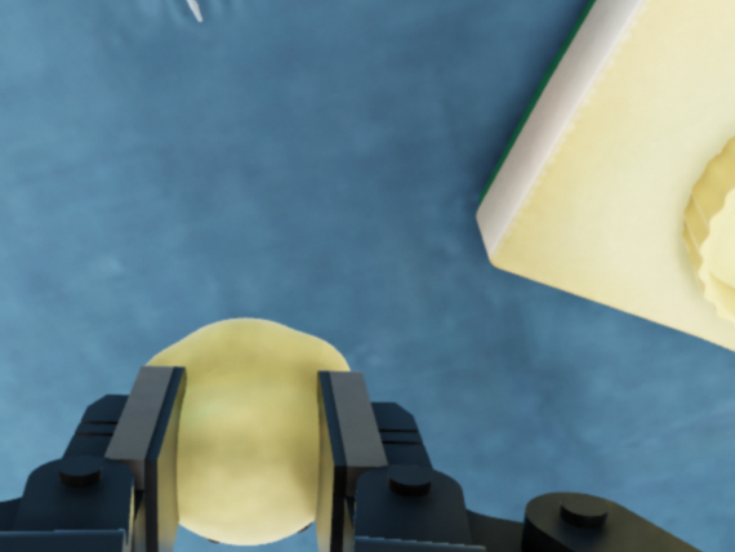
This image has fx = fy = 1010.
Point (609, 234) further away than point (543, 377)? Answer yes or no.
No
Point (633, 246) further away than point (381, 453)? Answer yes or no.
Yes
Point (547, 400) further away than point (219, 479)? Answer yes or no.
Yes
Please give distance of point (381, 453) from point (633, 246). A rough figure will do. Use a full sentence.
The distance separating point (381, 453) and point (633, 246) is roughly 0.10 metres.
What's the distance to point (344, 83) from the camera position? A rough figure will do. Use a full sentence.
The camera sees point (344, 83) at a depth of 0.21 metres.
How far is point (219, 479) from point (609, 234)? A rough figure will do. Use a full sentence.
The direct distance between point (219, 479) and point (609, 234) works out to 0.10 metres.
Point (344, 83) to point (547, 400), how far? A rough figure will do. Use a full sentence.
The distance of point (344, 83) from point (547, 400) is about 0.10 metres.
